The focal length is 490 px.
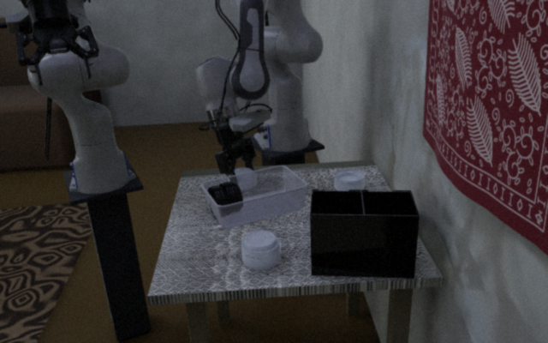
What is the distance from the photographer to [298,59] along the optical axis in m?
1.50

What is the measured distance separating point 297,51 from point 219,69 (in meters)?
0.29

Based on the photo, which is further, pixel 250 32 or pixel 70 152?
pixel 70 152

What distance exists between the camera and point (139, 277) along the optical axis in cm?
159.4

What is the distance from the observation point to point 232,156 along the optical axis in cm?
137.0

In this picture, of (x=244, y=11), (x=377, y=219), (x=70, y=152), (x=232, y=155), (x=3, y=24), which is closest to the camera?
(x=377, y=219)

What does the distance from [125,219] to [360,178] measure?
0.72 meters

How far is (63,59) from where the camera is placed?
4.122 ft

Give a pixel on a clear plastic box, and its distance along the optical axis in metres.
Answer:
(259, 201), 1.207 metres

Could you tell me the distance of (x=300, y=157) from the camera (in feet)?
5.59

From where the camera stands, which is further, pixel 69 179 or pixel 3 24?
pixel 69 179

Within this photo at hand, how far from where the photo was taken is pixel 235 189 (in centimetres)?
122.8

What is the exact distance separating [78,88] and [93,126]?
0.348 feet

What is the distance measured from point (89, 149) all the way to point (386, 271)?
0.85m

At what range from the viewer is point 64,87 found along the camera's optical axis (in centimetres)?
126.5

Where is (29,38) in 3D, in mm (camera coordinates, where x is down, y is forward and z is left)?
(-262, 970, 481)

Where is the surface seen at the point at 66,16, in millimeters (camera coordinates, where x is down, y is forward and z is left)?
(-308, 981, 414)

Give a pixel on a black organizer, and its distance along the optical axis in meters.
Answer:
(338, 218), 0.949 meters

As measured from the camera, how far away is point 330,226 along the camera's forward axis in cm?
95.9
